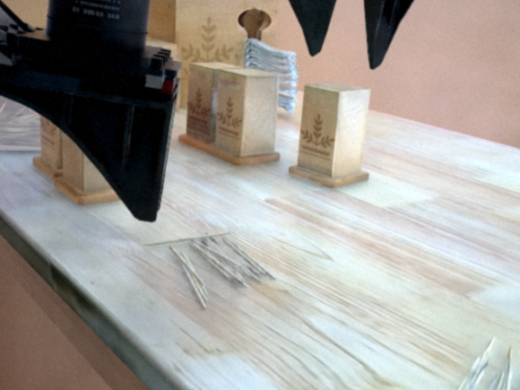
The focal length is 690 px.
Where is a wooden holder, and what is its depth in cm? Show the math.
Pixel: (333, 143)
Edges: (329, 177), (337, 82)
Span in pixels = √((337 - 329)² + (177 - 82)²) = 95 px
Physical span ≈ 8.6 cm
Depth = focal length · physical span / span in pixels = 690 · 8.6 / 95 = 62.5 cm
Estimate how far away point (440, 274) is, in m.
0.438
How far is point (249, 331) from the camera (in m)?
0.350
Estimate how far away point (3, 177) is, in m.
0.566
